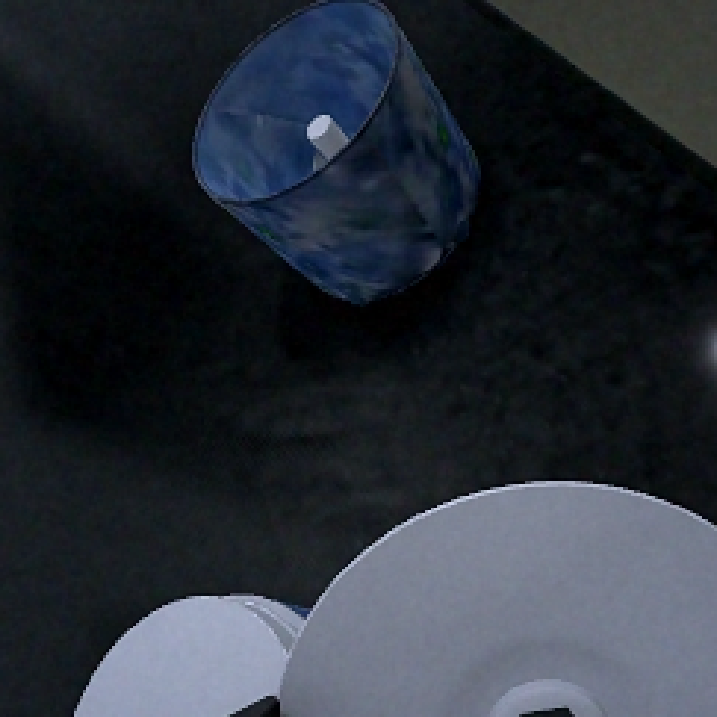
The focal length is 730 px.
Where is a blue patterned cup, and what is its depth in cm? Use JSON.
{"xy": [379, 208], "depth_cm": 25.1}
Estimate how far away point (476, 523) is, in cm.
10.5
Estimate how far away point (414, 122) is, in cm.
24.4
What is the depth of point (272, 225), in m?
0.25
